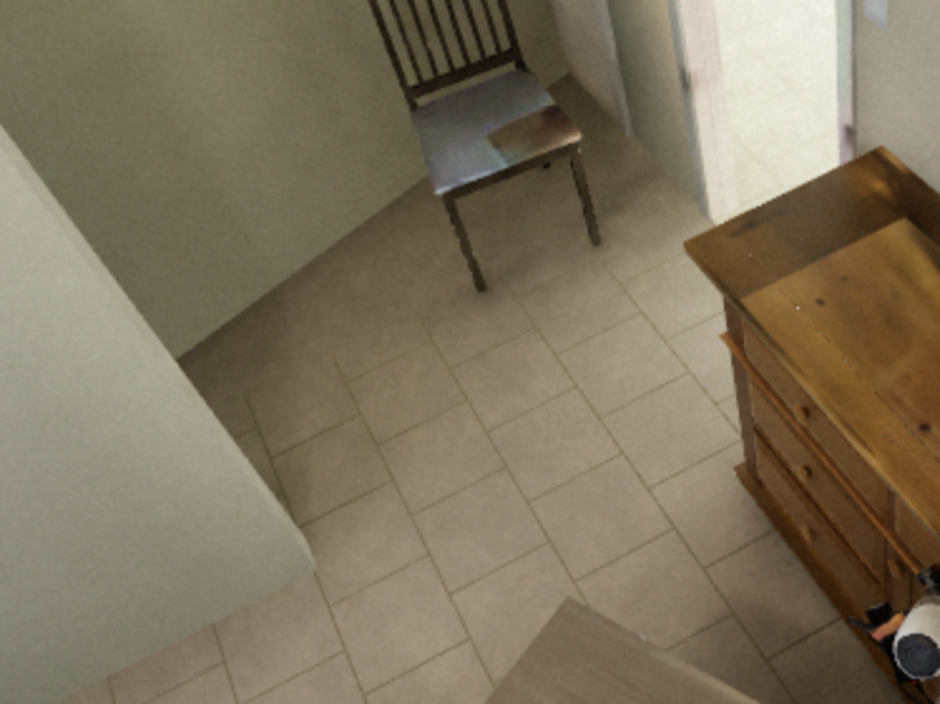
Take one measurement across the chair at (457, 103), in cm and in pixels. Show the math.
Actual size ≈ 40.8 cm
Opposite edges: (412, 120), (533, 75)
Size in pixels = √((533 − 412)² + (120 − 75)²) = 129 px
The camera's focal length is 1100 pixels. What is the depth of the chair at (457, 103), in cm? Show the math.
Distance from the camera = focal length × actual size ÷ size in pixels = 1100 × 40.8 ÷ 129 = 347.9 cm
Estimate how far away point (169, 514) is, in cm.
264.7
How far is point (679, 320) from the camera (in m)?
3.331
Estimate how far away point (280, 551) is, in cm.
290.7
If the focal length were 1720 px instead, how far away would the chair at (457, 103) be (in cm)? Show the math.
Distance from the camera = focal length × actual size ÷ size in pixels = 1720 × 40.8 ÷ 129 = 544.0 cm
